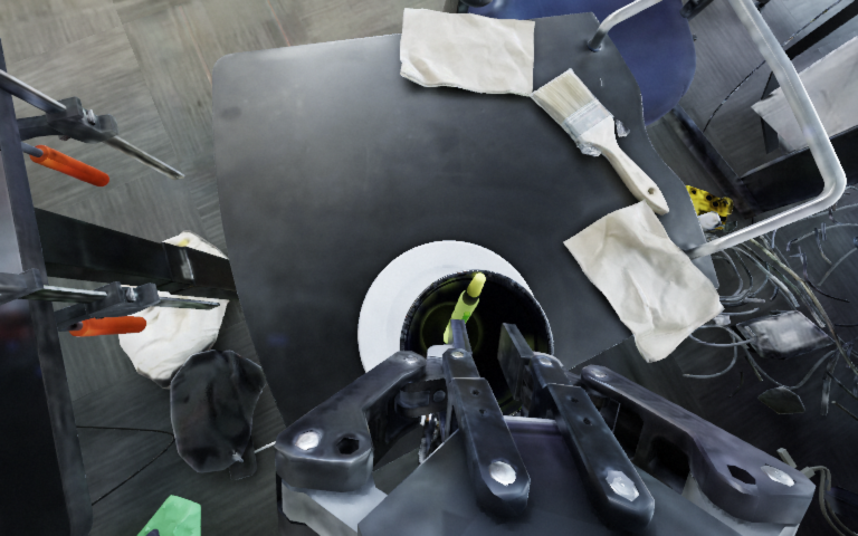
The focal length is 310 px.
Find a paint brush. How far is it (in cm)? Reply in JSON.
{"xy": [566, 108], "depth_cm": 36.3}
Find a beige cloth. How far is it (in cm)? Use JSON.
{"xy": [664, 276], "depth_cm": 34.5}
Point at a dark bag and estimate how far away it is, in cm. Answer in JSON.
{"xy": [223, 433], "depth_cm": 85.6}
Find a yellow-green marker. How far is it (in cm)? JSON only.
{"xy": [474, 289], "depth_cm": 18.2}
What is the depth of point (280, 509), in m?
0.08
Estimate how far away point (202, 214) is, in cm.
105.0
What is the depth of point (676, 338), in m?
0.34
